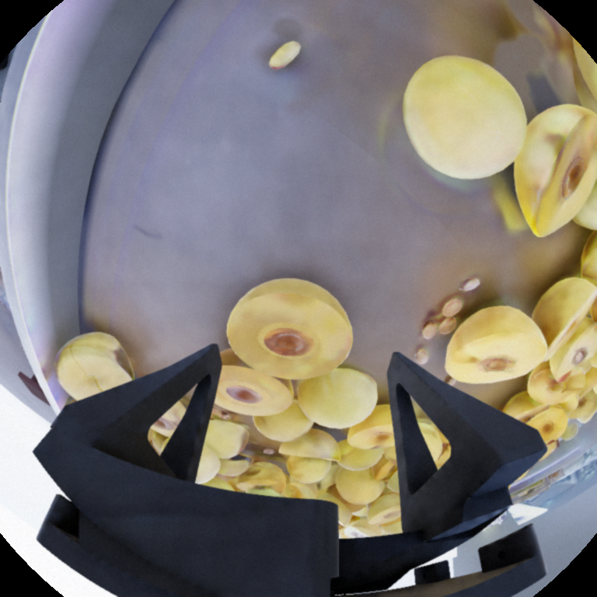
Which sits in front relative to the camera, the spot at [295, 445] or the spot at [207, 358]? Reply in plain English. Pretty sure it's the spot at [207, 358].
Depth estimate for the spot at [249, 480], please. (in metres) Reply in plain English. 0.27 m, roughly.
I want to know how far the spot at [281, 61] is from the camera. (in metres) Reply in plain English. 0.07 m or so.
